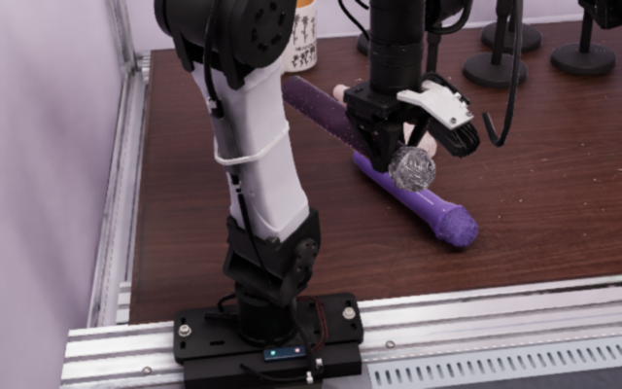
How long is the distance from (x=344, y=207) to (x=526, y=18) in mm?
726

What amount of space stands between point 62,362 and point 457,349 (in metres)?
0.424

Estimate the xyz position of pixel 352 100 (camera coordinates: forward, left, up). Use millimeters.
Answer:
(814, -44, 101)

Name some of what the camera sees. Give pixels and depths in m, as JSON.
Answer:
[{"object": "black stand", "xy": [604, 60], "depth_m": 1.299}]

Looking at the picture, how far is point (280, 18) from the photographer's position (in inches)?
22.46

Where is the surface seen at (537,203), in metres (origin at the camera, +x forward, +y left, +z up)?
(1.020, -0.305, -0.012)

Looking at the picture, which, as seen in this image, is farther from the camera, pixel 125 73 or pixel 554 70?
pixel 125 73

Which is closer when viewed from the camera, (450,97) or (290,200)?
(290,200)

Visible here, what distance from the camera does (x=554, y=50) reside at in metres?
1.353

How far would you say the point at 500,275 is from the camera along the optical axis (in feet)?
2.979

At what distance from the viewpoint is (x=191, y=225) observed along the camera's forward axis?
99.3cm

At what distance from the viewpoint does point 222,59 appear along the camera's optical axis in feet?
1.872

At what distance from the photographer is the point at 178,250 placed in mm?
953

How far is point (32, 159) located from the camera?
30.21 inches

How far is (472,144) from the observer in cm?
77.6

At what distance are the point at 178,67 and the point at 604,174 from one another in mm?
736

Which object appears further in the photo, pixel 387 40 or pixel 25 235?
pixel 387 40

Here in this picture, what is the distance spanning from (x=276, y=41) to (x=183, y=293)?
410 mm
